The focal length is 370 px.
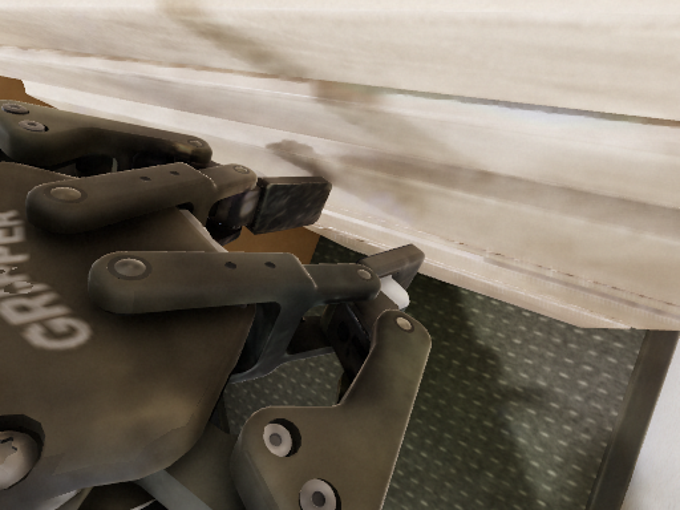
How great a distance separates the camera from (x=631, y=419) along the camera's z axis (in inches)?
20.83

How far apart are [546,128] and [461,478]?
28.99 inches

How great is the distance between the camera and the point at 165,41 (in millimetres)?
82

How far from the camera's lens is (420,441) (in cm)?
68.8

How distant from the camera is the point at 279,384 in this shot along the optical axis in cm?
82.9

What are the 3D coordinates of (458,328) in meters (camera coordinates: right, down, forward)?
(0.221, 0.137, 0.696)

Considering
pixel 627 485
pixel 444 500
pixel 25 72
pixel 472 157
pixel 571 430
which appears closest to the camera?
pixel 472 157

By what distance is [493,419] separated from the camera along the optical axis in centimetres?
64.6

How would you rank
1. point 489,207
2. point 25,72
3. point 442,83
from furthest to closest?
point 25,72, point 489,207, point 442,83

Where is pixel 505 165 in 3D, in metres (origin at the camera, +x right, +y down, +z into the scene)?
(0.036, -0.020, 0.082)

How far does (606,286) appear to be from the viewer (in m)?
0.175

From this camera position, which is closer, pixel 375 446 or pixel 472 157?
pixel 375 446

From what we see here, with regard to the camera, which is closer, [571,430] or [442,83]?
[442,83]

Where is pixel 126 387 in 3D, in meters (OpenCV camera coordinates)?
(-0.032, 0.020, 0.055)

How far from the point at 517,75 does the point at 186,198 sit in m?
0.081

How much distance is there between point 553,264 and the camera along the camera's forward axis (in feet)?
0.556

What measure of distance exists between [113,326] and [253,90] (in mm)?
63

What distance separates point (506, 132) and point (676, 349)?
0.581m

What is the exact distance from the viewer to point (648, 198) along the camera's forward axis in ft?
0.240

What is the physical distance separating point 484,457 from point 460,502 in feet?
0.291

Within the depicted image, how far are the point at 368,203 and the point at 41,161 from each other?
127mm

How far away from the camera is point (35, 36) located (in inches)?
4.45
